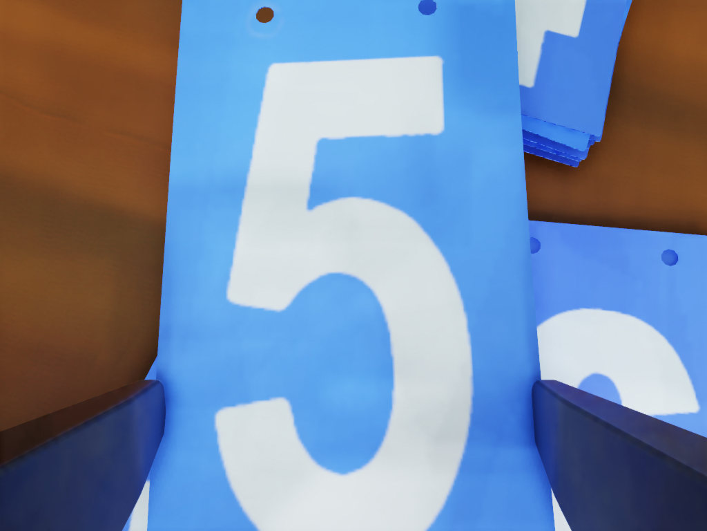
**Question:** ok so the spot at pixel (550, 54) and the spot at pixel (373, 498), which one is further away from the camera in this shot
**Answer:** the spot at pixel (550, 54)

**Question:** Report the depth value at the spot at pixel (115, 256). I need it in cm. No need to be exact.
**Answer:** approx. 16 cm

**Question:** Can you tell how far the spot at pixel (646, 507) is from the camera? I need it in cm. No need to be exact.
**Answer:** approx. 7 cm

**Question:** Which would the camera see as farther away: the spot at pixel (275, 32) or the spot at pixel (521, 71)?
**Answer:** the spot at pixel (521, 71)

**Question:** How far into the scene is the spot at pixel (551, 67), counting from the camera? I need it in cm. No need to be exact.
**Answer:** approx. 15 cm

